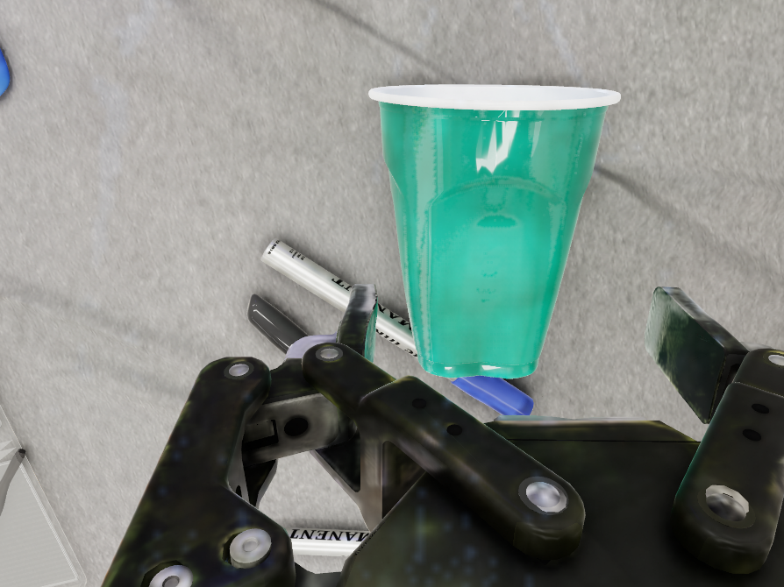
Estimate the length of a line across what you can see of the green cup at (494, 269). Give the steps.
Physical span ≈ 13.8 cm
Opposite edges: (494, 85), (494, 376)
Apparent span = 376 − 85 = 291 px
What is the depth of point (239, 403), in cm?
9.9
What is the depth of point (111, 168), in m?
0.266
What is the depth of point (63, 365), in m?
0.289
